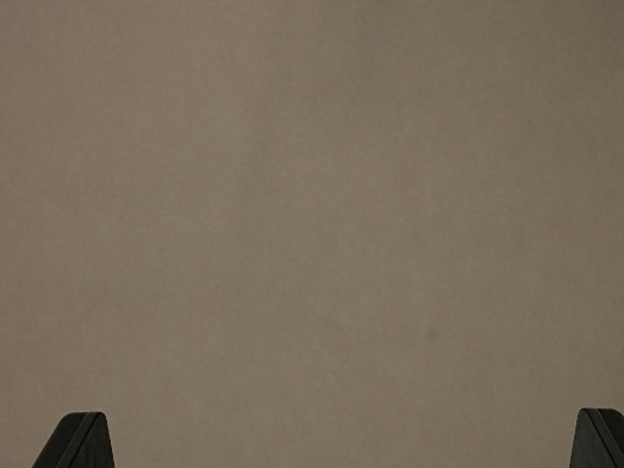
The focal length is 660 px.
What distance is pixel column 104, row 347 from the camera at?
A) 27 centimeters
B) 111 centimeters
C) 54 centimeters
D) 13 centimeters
A
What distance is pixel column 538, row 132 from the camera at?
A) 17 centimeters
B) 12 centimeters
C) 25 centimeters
C
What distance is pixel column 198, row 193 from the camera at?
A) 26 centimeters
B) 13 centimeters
A
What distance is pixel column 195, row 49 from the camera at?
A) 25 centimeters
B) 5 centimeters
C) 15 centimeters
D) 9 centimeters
A
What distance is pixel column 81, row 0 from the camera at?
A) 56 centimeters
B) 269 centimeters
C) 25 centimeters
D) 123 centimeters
C
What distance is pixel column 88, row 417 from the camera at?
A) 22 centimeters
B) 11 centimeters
B
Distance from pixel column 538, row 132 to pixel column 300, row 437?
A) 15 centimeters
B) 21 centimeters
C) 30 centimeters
A
